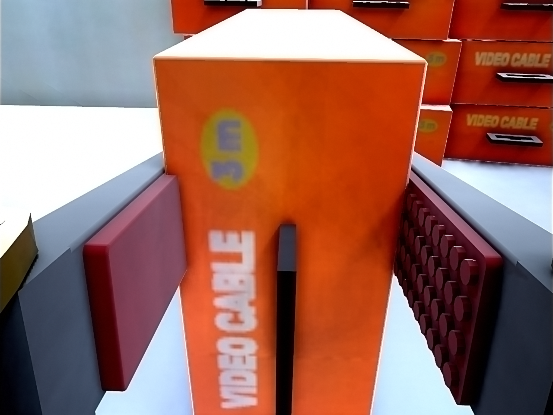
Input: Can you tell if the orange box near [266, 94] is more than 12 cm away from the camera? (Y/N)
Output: N
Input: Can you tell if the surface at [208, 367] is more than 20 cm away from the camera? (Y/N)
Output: N
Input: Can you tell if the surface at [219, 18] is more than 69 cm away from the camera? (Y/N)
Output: N
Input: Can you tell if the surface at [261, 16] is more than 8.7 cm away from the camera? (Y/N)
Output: Y
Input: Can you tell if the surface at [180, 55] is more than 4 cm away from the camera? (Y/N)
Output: Y
